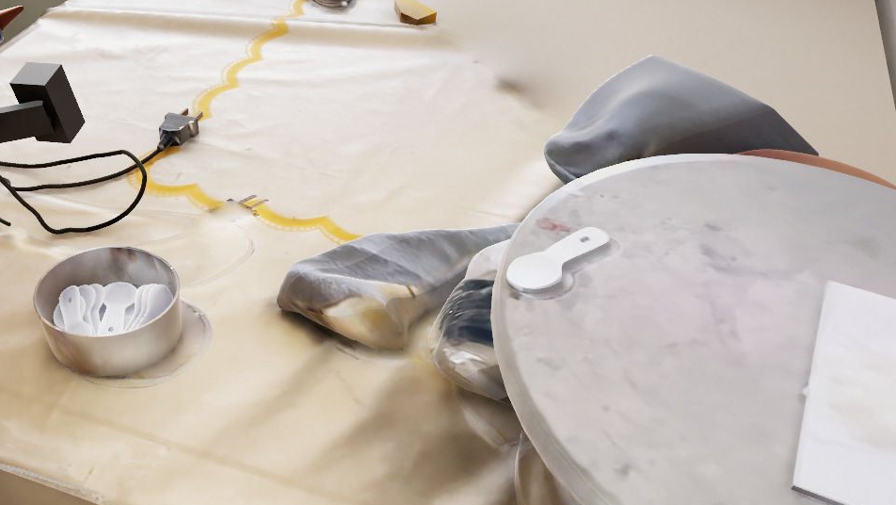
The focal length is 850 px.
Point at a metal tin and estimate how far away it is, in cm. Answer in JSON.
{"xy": [128, 259], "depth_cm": 63.1}
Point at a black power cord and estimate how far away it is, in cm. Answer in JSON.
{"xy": [100, 226], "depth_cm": 69.6}
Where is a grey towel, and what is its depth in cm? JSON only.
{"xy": [331, 286], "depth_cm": 58.7}
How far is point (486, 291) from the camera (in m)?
0.58
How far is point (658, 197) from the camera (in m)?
0.51
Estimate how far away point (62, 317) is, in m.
0.61
